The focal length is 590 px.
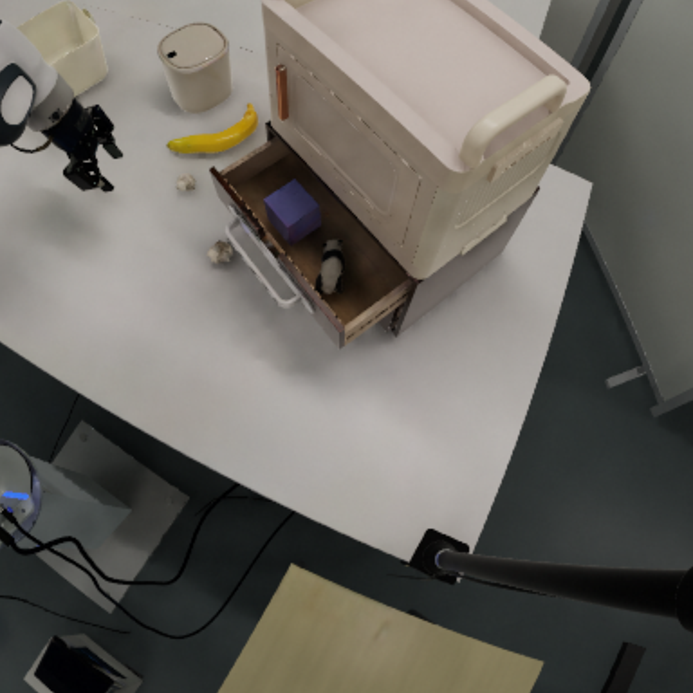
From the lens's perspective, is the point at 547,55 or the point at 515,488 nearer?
the point at 547,55

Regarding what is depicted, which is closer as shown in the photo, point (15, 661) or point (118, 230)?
point (118, 230)

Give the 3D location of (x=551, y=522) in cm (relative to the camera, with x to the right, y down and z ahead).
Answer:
(60.3, 53.0, 161.7)

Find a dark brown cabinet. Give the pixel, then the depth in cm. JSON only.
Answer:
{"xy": [271, 166], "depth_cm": 90.8}

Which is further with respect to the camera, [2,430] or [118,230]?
[2,430]

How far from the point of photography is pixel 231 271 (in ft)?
3.23

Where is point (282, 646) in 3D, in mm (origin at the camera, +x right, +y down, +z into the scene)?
(-95, 483, 852)

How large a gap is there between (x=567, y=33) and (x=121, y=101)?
126.0 cm

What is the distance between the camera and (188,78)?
981 millimetres

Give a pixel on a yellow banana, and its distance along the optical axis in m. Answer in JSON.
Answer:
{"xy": [226, 138], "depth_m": 1.035}

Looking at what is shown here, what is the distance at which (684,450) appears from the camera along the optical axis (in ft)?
5.58

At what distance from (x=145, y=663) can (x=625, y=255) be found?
1.85 metres

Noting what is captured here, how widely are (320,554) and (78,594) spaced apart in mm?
706

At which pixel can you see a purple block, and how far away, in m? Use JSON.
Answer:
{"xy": [289, 219], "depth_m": 0.814}

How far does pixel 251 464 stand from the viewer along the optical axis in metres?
0.89

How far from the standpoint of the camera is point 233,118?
1.09 metres

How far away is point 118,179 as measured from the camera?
1033 mm

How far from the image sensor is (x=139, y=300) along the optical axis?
3.144 ft

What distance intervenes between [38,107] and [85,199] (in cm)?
33.7

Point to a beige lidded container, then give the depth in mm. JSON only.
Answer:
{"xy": [201, 78], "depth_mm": 993}

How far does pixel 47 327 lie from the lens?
3.055ft
